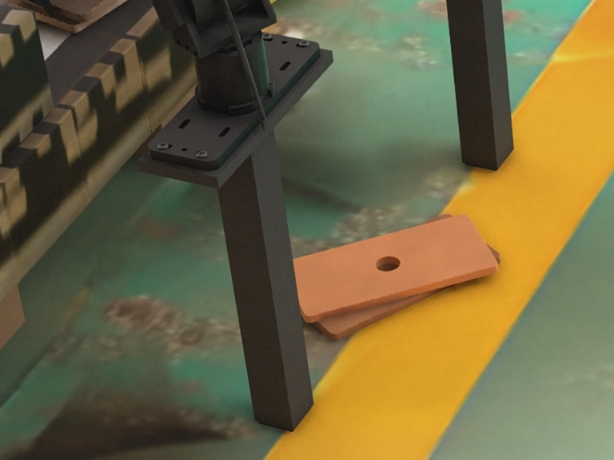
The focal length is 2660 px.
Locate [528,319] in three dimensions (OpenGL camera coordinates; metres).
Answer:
(0.219, -0.088, -2.631)

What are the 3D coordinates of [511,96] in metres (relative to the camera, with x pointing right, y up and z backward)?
(0.227, 0.149, -2.962)

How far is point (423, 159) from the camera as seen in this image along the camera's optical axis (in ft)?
9.450

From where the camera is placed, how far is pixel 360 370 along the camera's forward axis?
2.596m

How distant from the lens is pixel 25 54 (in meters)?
2.503

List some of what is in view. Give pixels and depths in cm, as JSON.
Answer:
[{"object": "panel", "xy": [454, 259], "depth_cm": 269.5}]

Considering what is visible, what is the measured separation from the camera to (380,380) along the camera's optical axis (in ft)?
8.462

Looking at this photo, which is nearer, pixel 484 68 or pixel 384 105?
pixel 484 68

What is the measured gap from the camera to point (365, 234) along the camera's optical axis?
2779mm

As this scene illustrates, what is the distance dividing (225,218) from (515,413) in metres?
0.346

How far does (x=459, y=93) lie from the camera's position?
9.212 ft

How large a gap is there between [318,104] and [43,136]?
20.98 inches

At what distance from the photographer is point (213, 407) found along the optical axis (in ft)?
8.448

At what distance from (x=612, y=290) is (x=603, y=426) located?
20.9 cm

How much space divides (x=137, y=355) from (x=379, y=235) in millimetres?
297

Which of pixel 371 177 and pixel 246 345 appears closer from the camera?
pixel 246 345

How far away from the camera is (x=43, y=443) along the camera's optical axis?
2560 mm
